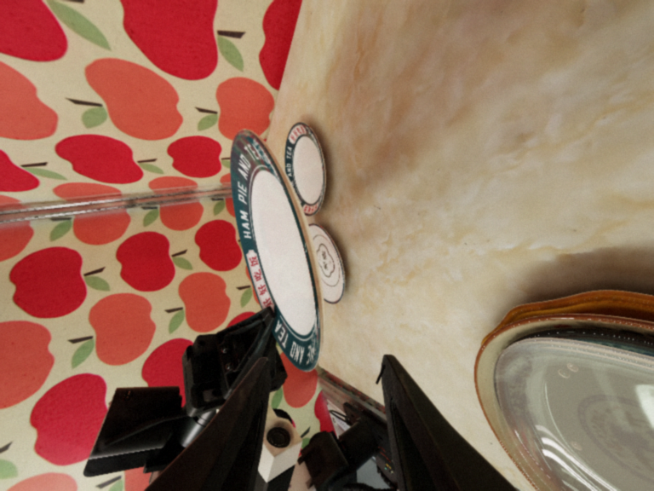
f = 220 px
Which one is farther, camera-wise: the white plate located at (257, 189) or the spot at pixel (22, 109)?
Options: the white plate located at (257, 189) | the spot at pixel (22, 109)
the spot at pixel (22, 109)
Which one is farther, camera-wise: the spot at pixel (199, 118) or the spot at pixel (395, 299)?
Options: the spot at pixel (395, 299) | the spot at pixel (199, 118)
the spot at pixel (199, 118)
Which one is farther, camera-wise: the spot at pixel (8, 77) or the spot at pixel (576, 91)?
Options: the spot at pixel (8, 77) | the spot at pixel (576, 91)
the spot at pixel (8, 77)
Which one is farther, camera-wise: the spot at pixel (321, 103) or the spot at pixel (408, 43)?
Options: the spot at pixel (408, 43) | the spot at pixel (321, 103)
the spot at pixel (321, 103)
